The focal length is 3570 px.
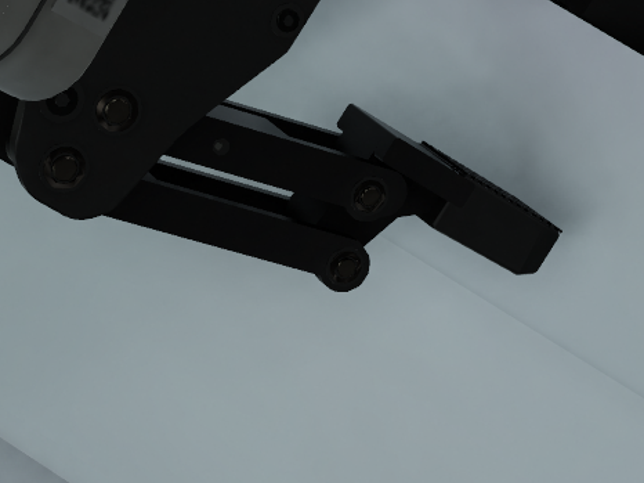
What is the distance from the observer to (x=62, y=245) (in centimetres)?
56.5

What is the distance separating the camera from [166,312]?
56.0cm

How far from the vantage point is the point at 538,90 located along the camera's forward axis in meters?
0.50

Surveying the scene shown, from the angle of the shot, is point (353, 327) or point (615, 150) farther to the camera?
point (353, 327)

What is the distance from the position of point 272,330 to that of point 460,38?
0.07 m

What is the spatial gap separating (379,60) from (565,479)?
0.233ft

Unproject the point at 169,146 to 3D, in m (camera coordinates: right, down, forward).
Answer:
(-0.020, -0.012, 0.468)

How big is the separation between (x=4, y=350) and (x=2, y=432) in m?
0.05

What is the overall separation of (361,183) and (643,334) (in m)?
0.06

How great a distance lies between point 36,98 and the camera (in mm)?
338

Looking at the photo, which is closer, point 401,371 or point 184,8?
point 184,8

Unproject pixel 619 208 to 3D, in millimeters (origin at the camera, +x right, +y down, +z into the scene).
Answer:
(42, -5, 502)

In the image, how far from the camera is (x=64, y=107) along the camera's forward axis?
0.46 meters

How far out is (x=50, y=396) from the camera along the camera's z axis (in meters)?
0.58

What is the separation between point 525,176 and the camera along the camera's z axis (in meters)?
0.51

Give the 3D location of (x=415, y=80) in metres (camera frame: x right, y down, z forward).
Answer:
(0.013, -0.023, 0.511)

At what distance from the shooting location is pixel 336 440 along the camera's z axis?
0.55m

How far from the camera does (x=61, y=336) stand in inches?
22.54

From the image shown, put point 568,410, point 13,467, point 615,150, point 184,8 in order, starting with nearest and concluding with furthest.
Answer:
point 184,8 < point 615,150 < point 568,410 < point 13,467

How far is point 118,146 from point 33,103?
1.3 cm

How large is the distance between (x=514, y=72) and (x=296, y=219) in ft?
0.12

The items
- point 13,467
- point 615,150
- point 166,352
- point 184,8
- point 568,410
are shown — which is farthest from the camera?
point 13,467

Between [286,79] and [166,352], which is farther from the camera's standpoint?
[166,352]
